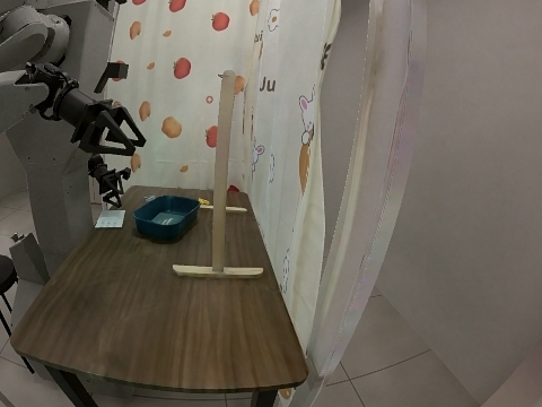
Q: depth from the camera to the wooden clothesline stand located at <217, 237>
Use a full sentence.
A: The wooden clothesline stand located at <217, 237> has a depth from the camera of 56.8cm.
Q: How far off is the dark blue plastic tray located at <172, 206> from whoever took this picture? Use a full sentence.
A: The dark blue plastic tray located at <172, 206> sits 91.1cm from the camera.
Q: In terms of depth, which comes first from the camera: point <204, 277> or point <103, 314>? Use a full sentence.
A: Of point <204, 277> and point <103, 314>, the camera is closer to point <103, 314>.
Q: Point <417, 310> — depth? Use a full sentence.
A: The distance between the lens and point <417, 310> is 136.8cm.
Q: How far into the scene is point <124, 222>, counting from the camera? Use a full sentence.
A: Point <124, 222> lies at roughly 77.7cm from the camera.
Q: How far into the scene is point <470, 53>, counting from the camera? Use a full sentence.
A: Point <470, 53> lies at roughly 92.8cm from the camera.
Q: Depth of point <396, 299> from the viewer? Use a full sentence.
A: The picture puts point <396, 299> at a depth of 157.4cm.
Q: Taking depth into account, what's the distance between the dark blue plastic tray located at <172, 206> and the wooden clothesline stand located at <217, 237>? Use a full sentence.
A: As the crow flies, the dark blue plastic tray located at <172, 206> to the wooden clothesline stand located at <217, 237> is 42.7cm.
